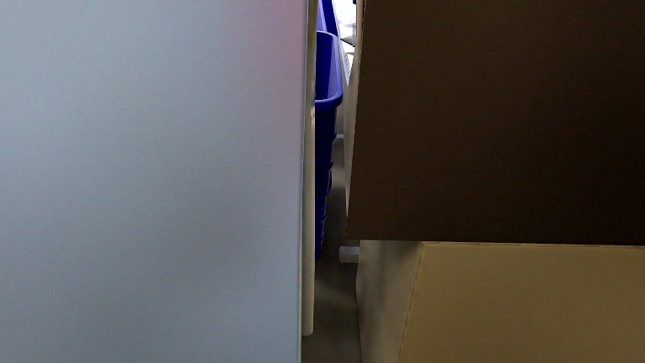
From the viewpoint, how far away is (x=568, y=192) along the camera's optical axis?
0.559 metres

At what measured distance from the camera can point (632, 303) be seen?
0.673 meters

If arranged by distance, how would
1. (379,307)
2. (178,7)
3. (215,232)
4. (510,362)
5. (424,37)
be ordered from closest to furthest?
(178,7)
(424,37)
(215,232)
(510,362)
(379,307)

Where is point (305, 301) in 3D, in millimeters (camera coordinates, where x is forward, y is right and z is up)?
(1263, -49, -340)

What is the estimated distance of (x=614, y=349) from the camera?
29.01 inches

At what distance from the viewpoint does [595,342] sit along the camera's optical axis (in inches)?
28.59

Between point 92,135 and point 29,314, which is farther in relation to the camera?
point 29,314

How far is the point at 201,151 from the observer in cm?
48.7

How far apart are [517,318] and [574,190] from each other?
0.791ft

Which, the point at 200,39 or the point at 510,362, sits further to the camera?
the point at 510,362

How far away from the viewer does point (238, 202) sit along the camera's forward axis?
1.735ft

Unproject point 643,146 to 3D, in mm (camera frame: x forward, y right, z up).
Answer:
(522, 377, 41)

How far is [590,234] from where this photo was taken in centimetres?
59.9

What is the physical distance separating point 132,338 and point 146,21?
49.7 centimetres

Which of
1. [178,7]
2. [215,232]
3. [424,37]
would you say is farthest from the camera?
[215,232]

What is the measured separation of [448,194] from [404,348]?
1.023ft

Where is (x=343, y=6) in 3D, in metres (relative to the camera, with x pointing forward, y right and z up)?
(1.657, 0.077, 0.653)

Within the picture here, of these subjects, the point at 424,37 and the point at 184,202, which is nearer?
the point at 424,37

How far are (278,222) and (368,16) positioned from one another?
25.8 cm

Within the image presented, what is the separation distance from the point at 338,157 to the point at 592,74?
1689mm

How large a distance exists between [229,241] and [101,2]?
301 mm

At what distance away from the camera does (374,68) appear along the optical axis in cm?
46.6

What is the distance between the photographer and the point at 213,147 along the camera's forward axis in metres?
0.484
